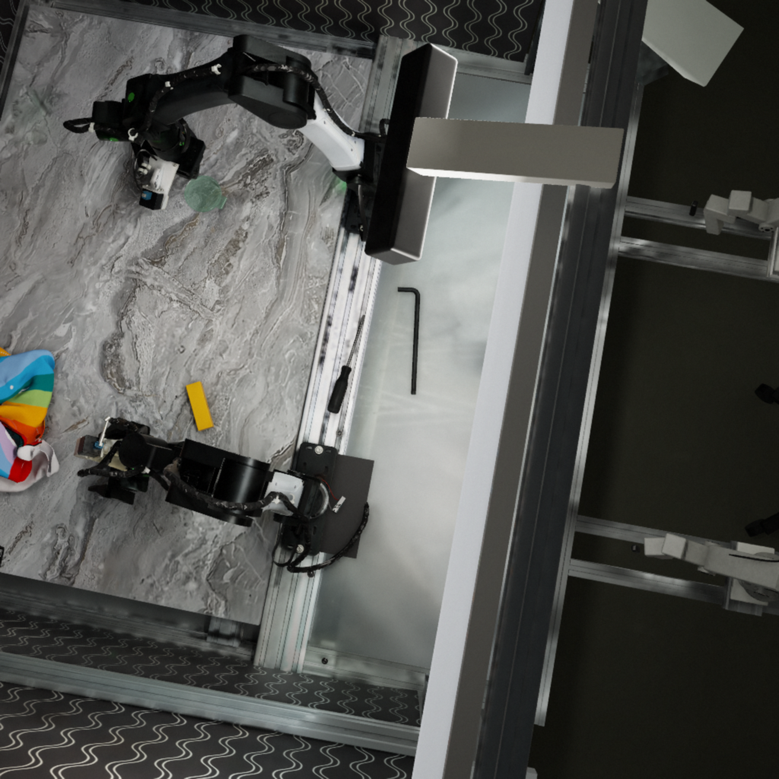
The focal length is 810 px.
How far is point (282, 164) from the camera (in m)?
1.571
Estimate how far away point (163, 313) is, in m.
1.542
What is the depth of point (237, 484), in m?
1.090
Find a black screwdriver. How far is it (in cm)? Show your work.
Pixel: (339, 385)
Opposite edges: (331, 413), (364, 315)
Size in pixels = √((364 - 331)² + (413 - 315)²) = 103 px
Actual size ≈ 19.3 cm
Depth = focal length · actual size / size in pixels = 810 · 19.3 / 103 = 151.8 cm
